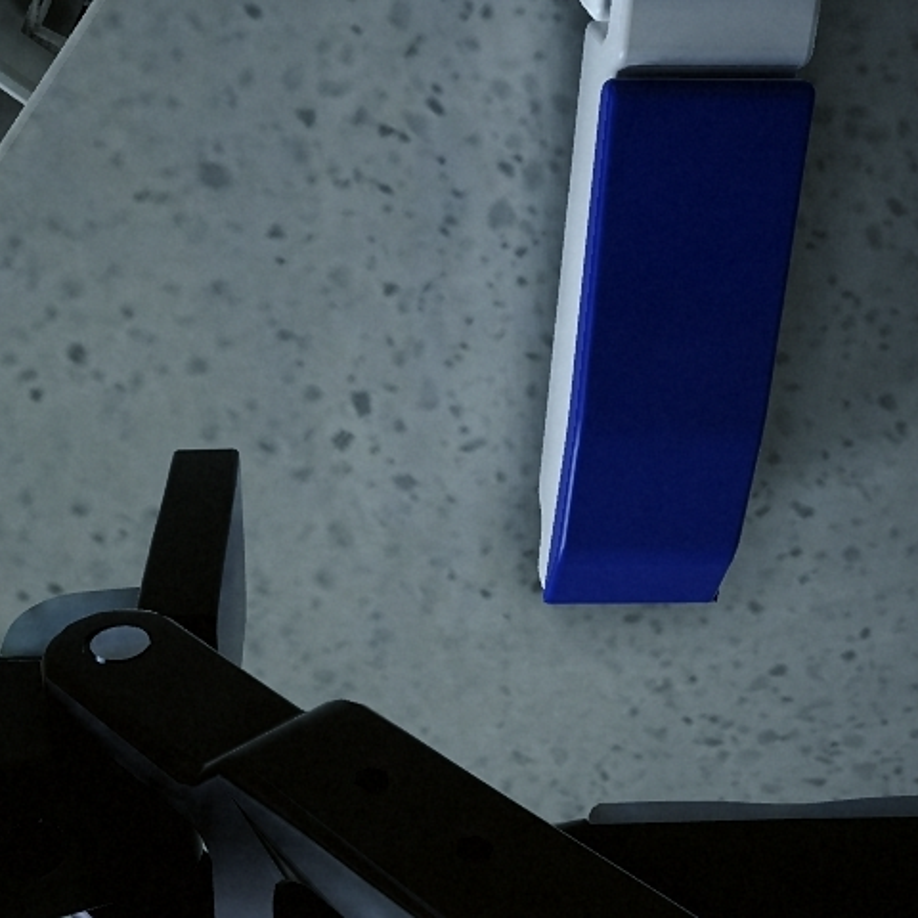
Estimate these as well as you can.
### In the wrist camera's image, what's the vertical gap between point (790, 580) and the gripper's pointing direction?
a) down: 6.8 centimetres
b) up: 6.8 centimetres
a) down: 6.8 centimetres

### Going by the picture from the wrist, should the gripper shift up or shift down to point at point (842, 639)?
a) up
b) down
b) down

### Point (790, 580) is how far from the camera?
a) 44.1 centimetres
b) 28.6 centimetres
b) 28.6 centimetres

### Quick check: fingertips to point (842, 639), along the approach axis, how far?
a) 14.5 centimetres
b) 9.2 centimetres
c) 5.8 centimetres
b) 9.2 centimetres

### left or right of the gripper, point (790, 580)?
a) right
b) left
a) right

### Point (842, 639), left or right of the fingertips, and how much?
a) left: 7.3 centimetres
b) right: 7.3 centimetres
b) right: 7.3 centimetres

